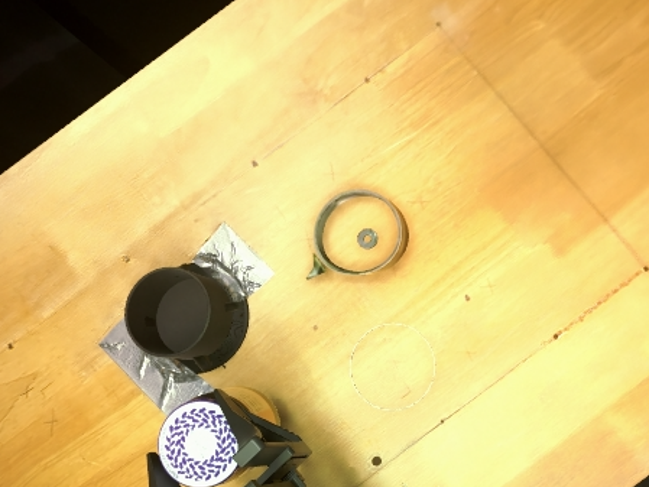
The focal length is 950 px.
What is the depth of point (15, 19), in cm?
109.8
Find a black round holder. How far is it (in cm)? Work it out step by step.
Position in the image: (164, 353)
Edge pixels: (131, 379), (257, 254)
Apparent span = √((257 - 131)² + (379 - 254)²) = 177 px
Real span ≈ 16.6 cm
Distance from the camera = focal length · real span / apparent span = 950 · 16.6 / 177 = 89.1 cm
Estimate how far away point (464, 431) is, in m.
0.854
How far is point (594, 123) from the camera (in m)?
0.886
